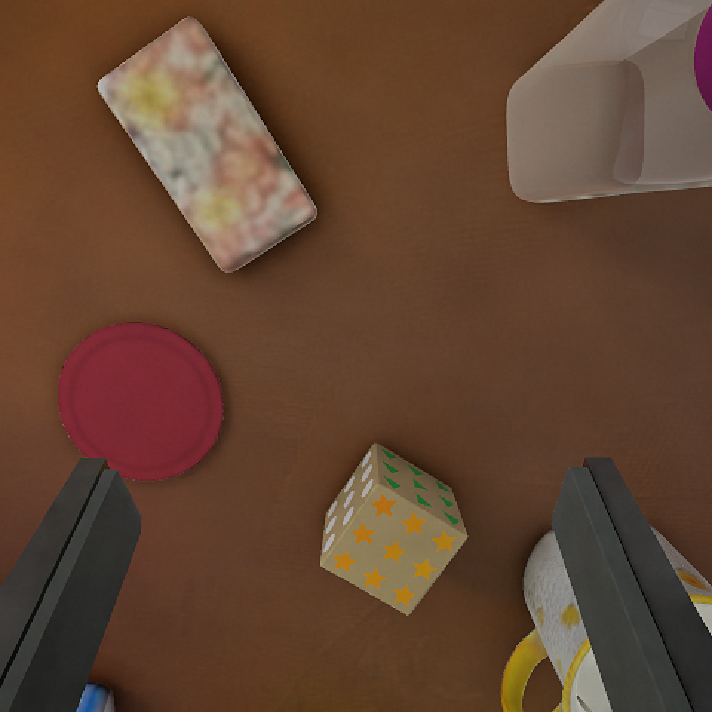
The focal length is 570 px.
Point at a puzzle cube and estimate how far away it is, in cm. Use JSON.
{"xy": [413, 537], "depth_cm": 27.6}
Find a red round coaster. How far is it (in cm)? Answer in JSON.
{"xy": [111, 387], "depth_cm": 31.1}
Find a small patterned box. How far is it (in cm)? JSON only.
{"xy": [257, 211], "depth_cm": 27.4}
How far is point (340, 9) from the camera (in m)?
0.272
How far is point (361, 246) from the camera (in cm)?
29.7
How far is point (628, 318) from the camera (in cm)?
30.5
